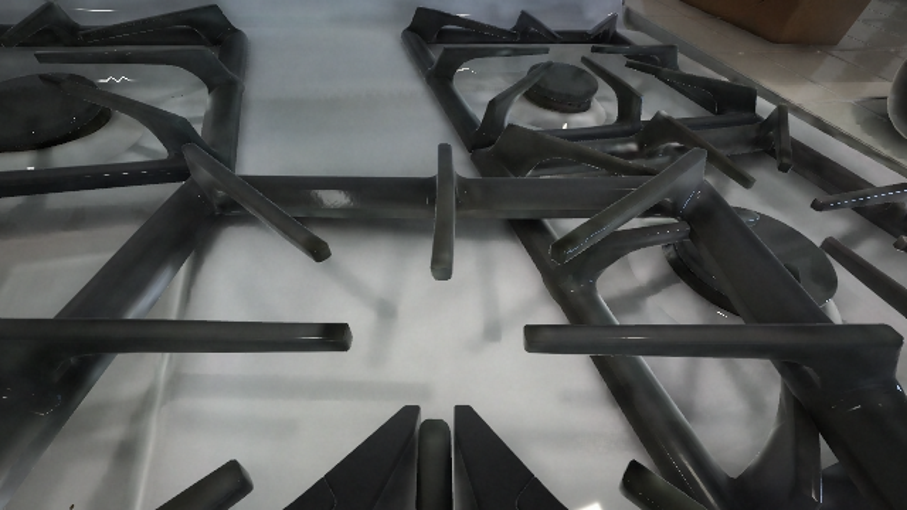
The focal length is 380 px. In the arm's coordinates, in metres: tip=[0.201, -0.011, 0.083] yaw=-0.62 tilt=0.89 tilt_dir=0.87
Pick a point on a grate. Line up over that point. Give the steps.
Grate: at (217, 140)
Where the gripper would land: (424, 464)
Gap right in the image ≈ -0.129 m
Gap up in the image ≈ 0.166 m
Image right, in the arm's axes = (cos(yaw), sin(yaw)) = (cos(-0.62), sin(-0.62)) = (0.814, -0.581)
Image up, in the arm's axes = (-sin(yaw), cos(yaw)) = (0.581, 0.814)
Move = gap right × image right + gap up × image up = -0.129 × (0.814, -0.581) + 0.166 × (0.581, 0.814) = (-0.009, 0.210) m
New position = tip + move = (0.201, -0.011) + (-0.009, 0.210) = (0.192, 0.199) m
Distance to move = √((-0.009)² + 0.210²) = 0.210 m
Lined up before the move (within 0.02 m)? 0.210 ≥ 0.02, so no
